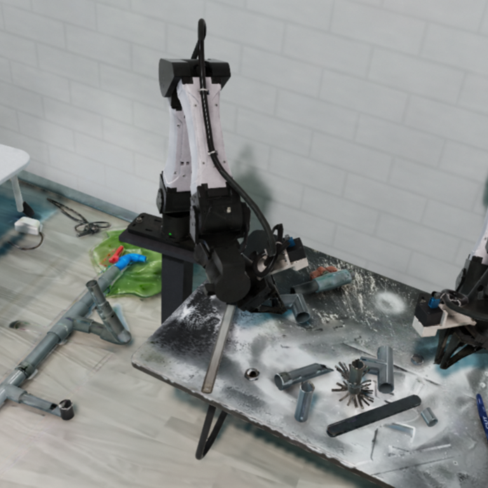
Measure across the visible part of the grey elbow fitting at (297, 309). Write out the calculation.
Actual size ≈ 5.6 cm
Opposite edges: (290, 294), (303, 322)
Size in the image = √((303 - 290)² + (322 - 294)²) = 31 px
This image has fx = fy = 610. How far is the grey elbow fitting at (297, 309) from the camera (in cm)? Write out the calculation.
Depth = focal length × actual size / size in the image = 610 × 5.6 / 31 = 110.2 cm
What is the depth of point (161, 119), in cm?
162.1
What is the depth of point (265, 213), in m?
1.644
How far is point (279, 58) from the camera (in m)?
1.404
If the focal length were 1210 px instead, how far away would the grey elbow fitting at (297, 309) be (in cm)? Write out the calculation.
Depth = focal length × actual size / size in the image = 1210 × 5.6 / 31 = 218.6 cm
